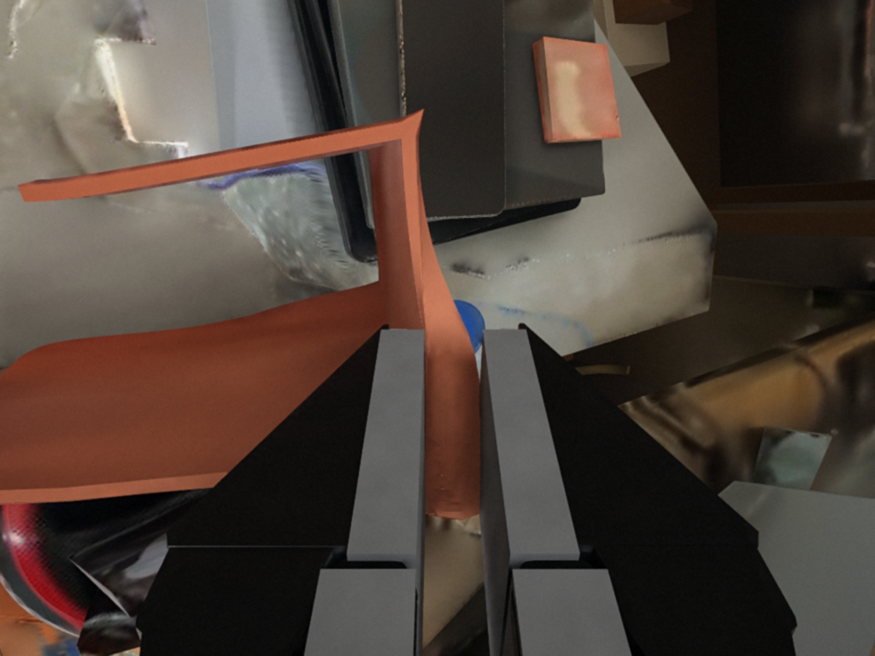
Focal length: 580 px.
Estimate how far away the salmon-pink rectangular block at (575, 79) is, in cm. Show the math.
Physical size ≈ 6.6 cm
Opposite edges: (570, 40), (583, 140)
Size in the image = √((583 − 570)² + (140 − 40)²) = 101 px
Depth = focal length × physical size ÷ size in the image = 580 × 6.6 ÷ 101 = 37.9 cm
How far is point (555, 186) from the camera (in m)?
0.42
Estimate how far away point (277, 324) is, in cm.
22.4
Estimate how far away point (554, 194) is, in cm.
42.0
